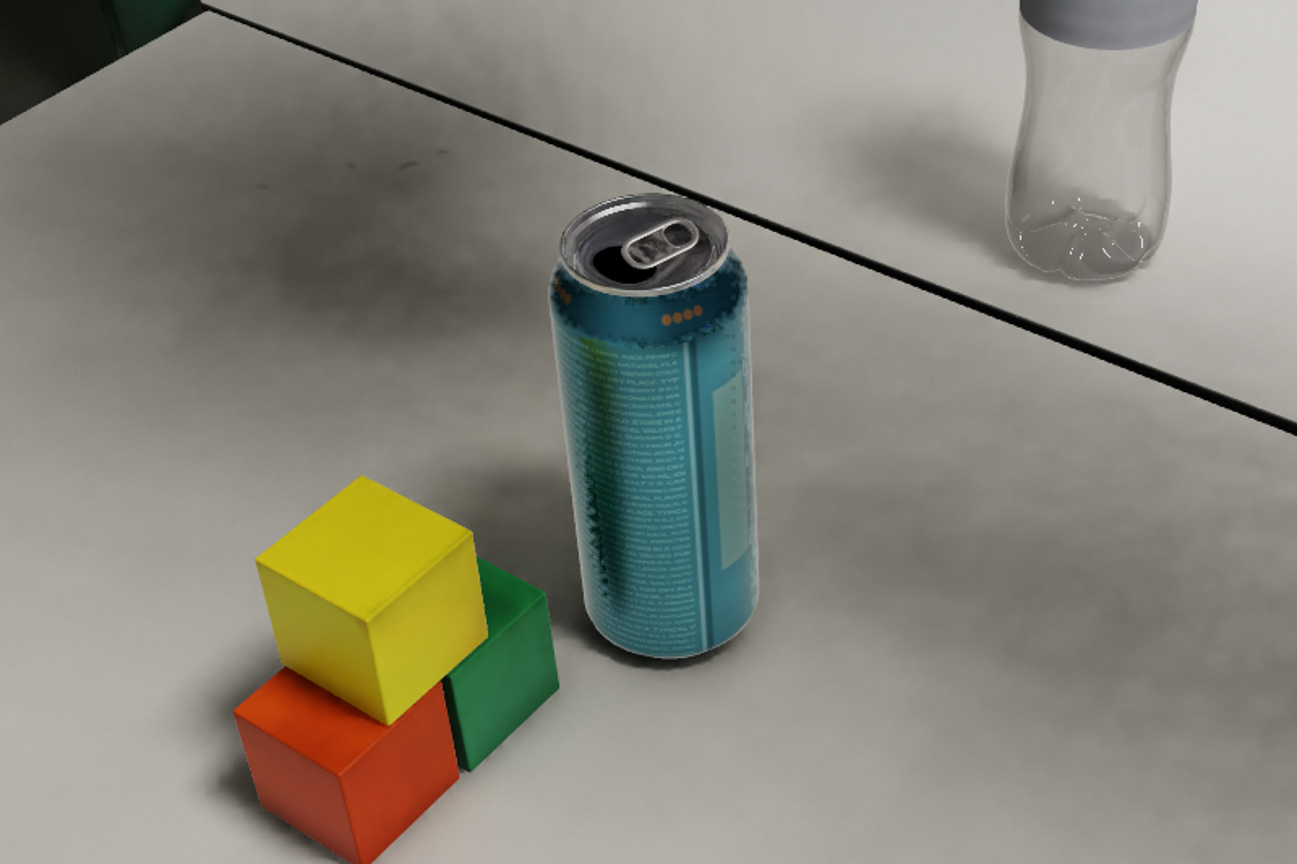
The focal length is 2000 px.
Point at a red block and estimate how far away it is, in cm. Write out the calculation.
Pixel: (300, 754)
Edges: (280, 670), (419, 815)
Span in pixels = sqrt((419 - 280)^2 + (815 - 670)^2) = 201 px
True span: about 6.8 cm
Distance from the camera = focal length * true span / span in pixels = 2000 * 6.8 / 201 = 67.7 cm
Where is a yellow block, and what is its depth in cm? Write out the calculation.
Pixel: (375, 637)
Edges: (305, 518), (445, 674)
Span in pixels = sqrt((445 - 305)^2 + (674 - 518)^2) = 210 px
True span: about 6.8 cm
Distance from the camera = focal length * true span / span in pixels = 2000 * 6.8 / 210 = 64.8 cm
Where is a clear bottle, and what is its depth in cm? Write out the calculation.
Pixel: (1090, 206)
Edges: (1018, 132), (1170, 142)
Span in pixels = sqrt((1170 - 1018)^2 + (142 - 132)^2) = 152 px
True span: about 6.5 cm
Distance from the camera = focal length * true span / span in pixels = 2000 * 6.5 / 152 = 85.5 cm
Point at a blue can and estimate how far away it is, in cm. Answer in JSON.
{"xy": [689, 360], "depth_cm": 62.9}
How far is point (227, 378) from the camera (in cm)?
86.3
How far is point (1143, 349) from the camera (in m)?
0.850
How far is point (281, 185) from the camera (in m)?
0.973
